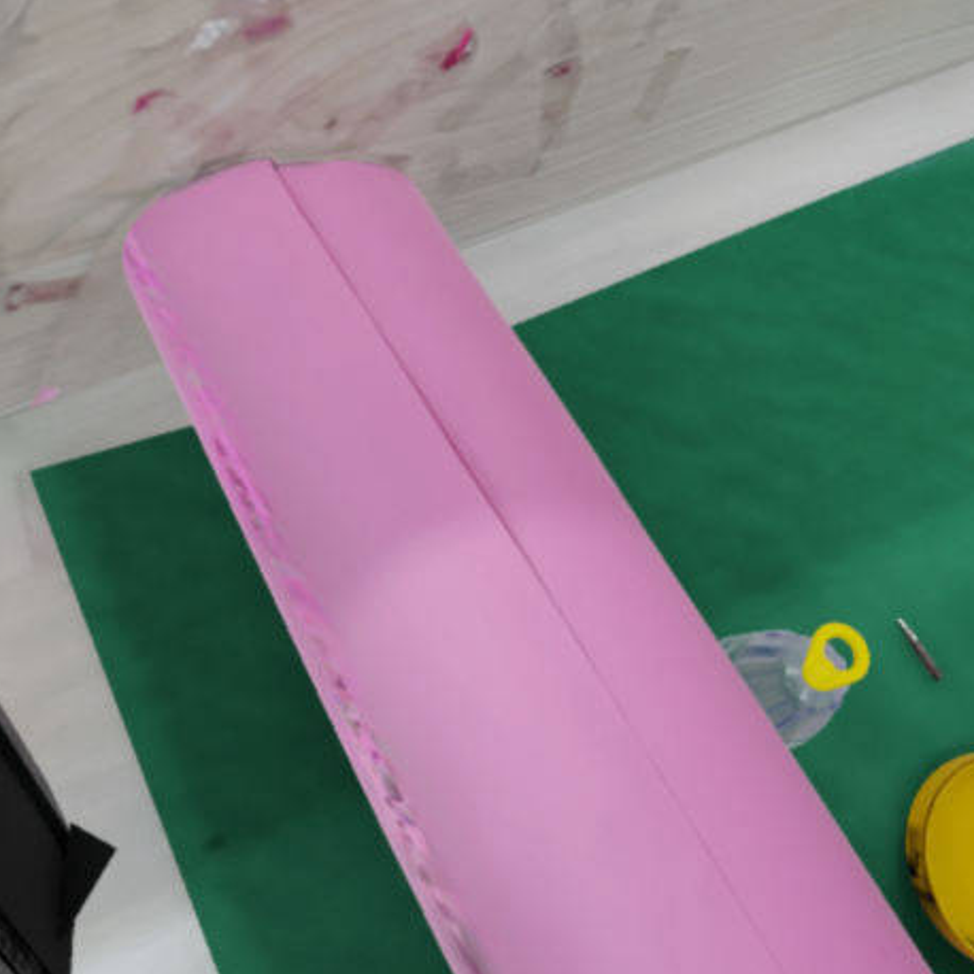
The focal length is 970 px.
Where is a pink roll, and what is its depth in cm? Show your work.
Pixel: (509, 615)
Edge pixels: (353, 768), (667, 566)
Span in the image = sqrt((667 - 353)**2 + (768 - 566)**2) = 373 px
Real span ~ 11.3 cm
Distance = focal length * real span / span in the image = 970 * 11.3 / 373 = 29.4 cm
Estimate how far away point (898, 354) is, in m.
0.445
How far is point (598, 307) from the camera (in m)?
0.441
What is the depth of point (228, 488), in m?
0.311
